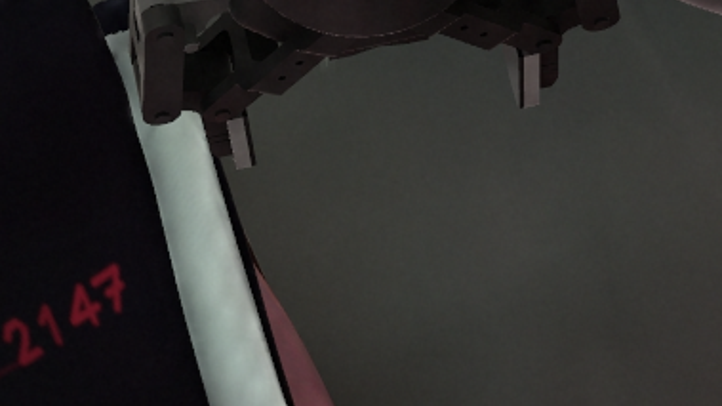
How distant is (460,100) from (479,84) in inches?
0.65

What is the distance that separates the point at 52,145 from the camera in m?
1.19

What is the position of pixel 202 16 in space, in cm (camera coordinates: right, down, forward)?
(-4.6, -5.5, 91.1)

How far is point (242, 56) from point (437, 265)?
100.7cm

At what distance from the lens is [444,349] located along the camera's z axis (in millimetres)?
1909

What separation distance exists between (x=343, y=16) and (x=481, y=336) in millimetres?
1059

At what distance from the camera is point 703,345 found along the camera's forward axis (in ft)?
6.25

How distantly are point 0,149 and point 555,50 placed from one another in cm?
29.2

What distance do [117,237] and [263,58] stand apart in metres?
0.26

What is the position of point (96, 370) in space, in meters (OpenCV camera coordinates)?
(-0.098, 0.062, 1.155)

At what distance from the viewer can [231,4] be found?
90.5 cm

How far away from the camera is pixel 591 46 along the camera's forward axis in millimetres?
2003

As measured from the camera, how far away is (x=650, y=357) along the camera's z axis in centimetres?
190.3

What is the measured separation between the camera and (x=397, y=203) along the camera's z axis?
6.418 ft

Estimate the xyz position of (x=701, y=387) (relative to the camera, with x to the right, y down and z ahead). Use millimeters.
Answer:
(206, 112, 1893)

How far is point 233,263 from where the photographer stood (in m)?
1.19

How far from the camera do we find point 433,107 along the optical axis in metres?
1.99
